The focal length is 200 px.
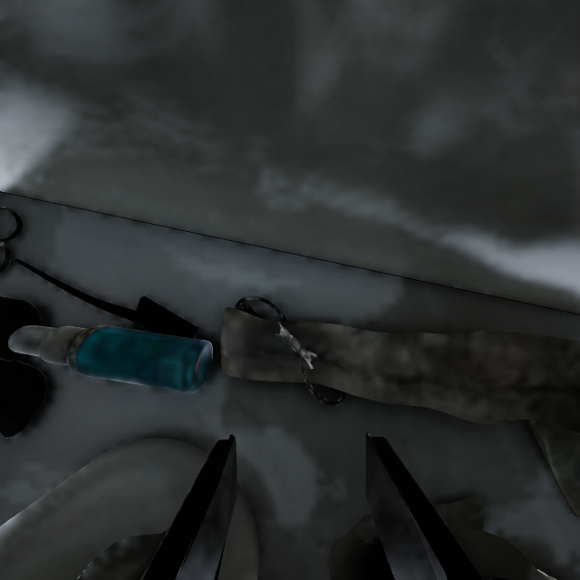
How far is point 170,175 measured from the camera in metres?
0.08

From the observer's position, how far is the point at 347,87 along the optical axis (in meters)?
0.04

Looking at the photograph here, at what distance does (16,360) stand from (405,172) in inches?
8.80

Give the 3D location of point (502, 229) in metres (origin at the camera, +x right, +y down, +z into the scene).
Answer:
(0.069, -0.020, 0.066)

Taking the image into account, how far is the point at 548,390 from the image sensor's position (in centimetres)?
10.1

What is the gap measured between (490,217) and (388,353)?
7.1 centimetres

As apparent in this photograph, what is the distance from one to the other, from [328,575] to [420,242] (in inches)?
7.01

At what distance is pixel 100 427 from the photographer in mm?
120

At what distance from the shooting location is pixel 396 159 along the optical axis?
0.05 m

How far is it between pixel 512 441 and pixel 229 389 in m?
0.17

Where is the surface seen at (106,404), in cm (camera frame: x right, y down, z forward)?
(-11.0, 6.8, 12.2)

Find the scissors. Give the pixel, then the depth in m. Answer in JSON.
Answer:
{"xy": [4, 266], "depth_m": 0.132}

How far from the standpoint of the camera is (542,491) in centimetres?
11.5

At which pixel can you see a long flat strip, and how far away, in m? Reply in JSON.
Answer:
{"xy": [435, 365], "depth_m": 0.107}

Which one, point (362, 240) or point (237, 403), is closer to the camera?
point (362, 240)

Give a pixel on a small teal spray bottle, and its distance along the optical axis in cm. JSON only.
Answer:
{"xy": [114, 352], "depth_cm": 10.0}

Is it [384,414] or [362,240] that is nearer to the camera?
[362,240]

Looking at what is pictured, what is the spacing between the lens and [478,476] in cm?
11.6

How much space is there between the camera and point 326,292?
132 millimetres

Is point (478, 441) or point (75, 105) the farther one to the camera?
point (478, 441)

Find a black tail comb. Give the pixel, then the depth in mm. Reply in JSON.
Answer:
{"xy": [177, 325], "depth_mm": 125}
